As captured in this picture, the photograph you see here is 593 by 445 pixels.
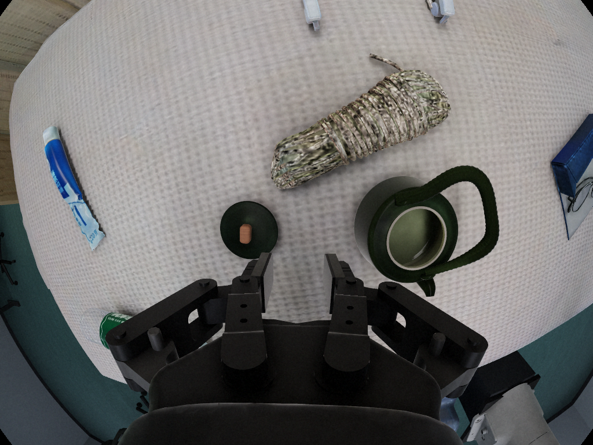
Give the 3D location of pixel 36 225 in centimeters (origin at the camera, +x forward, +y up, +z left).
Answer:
(30.0, -0.6, 51.5)

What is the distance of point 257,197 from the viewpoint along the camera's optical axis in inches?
9.88

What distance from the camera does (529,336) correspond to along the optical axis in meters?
0.268

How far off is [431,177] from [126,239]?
37.8 cm

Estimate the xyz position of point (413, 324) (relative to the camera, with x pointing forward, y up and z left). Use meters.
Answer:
(0.084, -0.040, -0.046)

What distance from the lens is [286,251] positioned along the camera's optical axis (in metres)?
0.263

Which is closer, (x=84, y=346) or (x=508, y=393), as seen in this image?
(x=508, y=393)

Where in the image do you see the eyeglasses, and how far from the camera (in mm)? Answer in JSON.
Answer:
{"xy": [576, 204], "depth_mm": 198}

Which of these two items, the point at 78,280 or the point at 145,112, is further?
the point at 78,280

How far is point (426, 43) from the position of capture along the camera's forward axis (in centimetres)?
19.2

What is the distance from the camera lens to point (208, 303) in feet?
0.341

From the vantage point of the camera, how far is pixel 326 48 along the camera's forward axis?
206 millimetres

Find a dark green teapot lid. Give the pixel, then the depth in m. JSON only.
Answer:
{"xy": [257, 229], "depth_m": 0.239}

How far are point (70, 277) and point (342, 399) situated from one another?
1.653ft

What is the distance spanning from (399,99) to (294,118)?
102mm

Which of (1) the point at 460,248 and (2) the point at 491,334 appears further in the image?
(2) the point at 491,334

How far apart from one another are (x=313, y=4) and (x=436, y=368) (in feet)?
0.880

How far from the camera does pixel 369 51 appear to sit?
202 millimetres

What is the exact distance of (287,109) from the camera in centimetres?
22.6
